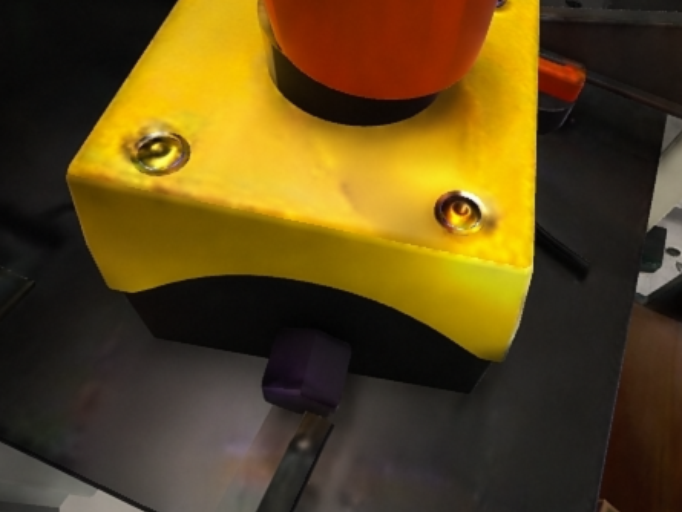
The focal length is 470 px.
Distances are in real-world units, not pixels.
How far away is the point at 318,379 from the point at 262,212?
3.8 cm

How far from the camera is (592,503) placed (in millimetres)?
103

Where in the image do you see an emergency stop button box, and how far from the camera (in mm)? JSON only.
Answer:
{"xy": [348, 129], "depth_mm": 78}

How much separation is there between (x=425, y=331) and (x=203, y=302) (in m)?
0.045

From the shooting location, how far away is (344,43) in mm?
60

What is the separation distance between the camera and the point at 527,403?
11.3 cm

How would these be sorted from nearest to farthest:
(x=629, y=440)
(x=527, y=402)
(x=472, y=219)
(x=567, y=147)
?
1. (x=472, y=219)
2. (x=527, y=402)
3. (x=567, y=147)
4. (x=629, y=440)

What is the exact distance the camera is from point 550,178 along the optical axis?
5.70 inches

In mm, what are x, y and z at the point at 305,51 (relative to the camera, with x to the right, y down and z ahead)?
(-4, -28, 65)

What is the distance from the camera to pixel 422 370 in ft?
0.353

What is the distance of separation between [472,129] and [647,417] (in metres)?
0.865

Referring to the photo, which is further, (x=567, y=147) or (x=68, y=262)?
(x=567, y=147)

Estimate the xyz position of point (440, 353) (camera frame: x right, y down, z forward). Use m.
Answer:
(0.022, 0.021, 0.099)

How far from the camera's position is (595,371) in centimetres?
11.6

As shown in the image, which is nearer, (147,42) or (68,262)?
(68,262)

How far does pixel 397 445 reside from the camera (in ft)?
0.359

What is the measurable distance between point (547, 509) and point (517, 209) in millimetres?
75

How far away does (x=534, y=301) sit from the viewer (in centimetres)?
12.5
